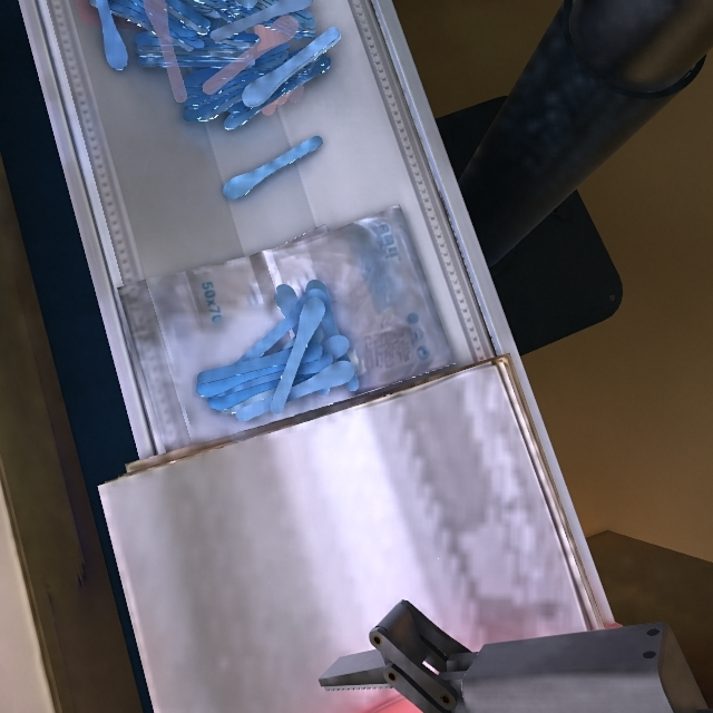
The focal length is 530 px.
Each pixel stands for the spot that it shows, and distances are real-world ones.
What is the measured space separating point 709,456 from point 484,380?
1.142 meters

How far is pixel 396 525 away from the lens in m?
0.509

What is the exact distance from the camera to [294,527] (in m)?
0.489

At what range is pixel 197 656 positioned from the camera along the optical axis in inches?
16.72

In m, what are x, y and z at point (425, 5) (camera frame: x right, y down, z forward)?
(0.186, -0.952, 1.441)

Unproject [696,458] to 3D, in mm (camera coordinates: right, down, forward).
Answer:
(842, 252, 1316)

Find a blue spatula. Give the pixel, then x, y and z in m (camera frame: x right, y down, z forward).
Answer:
(234, 186), at (-0.130, -0.182, 0.569)

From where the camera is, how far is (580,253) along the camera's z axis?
110.7cm

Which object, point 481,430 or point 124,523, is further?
point 481,430

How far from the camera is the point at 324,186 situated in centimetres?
57.4

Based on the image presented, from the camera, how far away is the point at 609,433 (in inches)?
51.41

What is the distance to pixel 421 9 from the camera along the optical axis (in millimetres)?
1438

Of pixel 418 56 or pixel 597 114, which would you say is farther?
pixel 418 56

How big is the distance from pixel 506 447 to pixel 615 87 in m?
0.368

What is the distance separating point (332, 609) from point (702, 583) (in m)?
0.727

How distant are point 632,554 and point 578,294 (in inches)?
21.27

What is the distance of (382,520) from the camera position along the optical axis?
509 millimetres

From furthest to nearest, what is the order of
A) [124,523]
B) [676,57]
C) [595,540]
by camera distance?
[595,540] > [676,57] > [124,523]

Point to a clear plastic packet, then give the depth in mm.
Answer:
(402, 325), 535 mm
